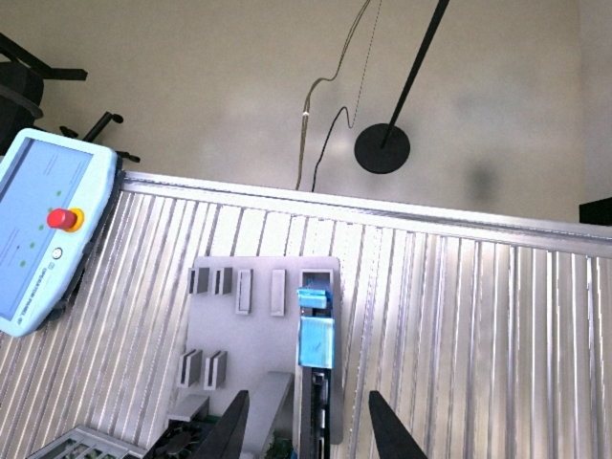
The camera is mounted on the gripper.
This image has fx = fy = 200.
Which one is more in the foreground, the surface at (162, 274) or the hard drive at (306, 446)?
the hard drive at (306, 446)
Which is at less depth: the surface at (142, 426) or the surface at (458, 196)?
the surface at (142, 426)
Relative to the surface at (210, 239), how far back does the surface at (338, 138) sit? A rough figure will do.
86 centimeters
